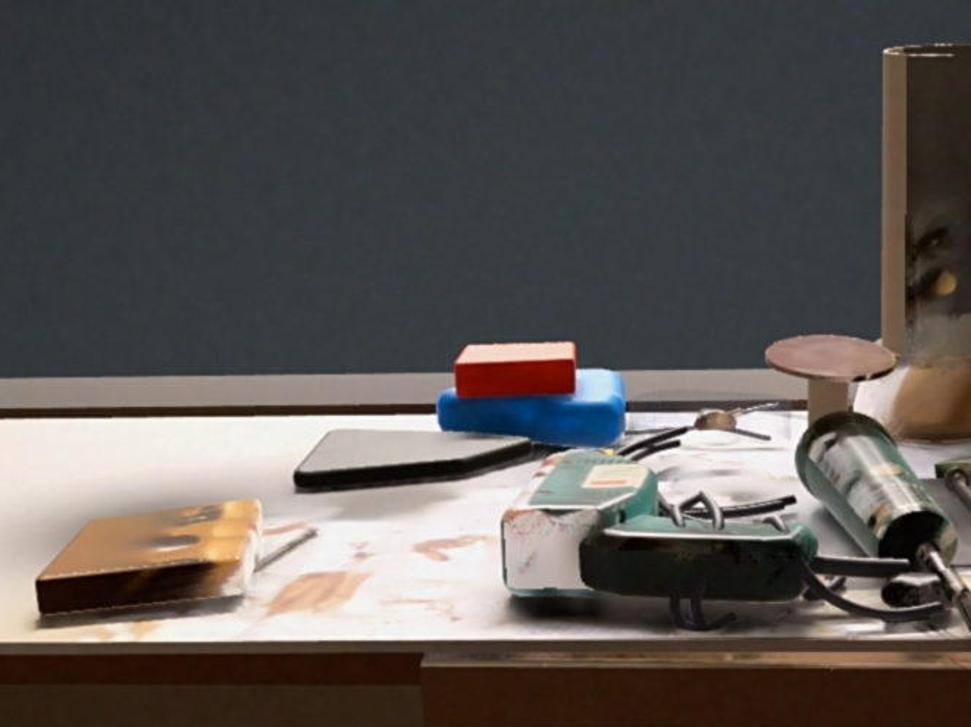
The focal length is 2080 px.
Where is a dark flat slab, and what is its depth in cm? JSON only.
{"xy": [441, 457], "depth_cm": 161.0}
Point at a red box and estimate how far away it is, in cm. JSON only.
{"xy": [553, 359], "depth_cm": 167.8}
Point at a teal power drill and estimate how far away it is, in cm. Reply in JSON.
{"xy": [583, 507], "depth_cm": 130.7}
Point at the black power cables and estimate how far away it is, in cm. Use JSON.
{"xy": [912, 595], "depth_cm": 126.7}
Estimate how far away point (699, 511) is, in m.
1.470
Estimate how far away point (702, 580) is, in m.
1.275
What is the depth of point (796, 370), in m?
1.462
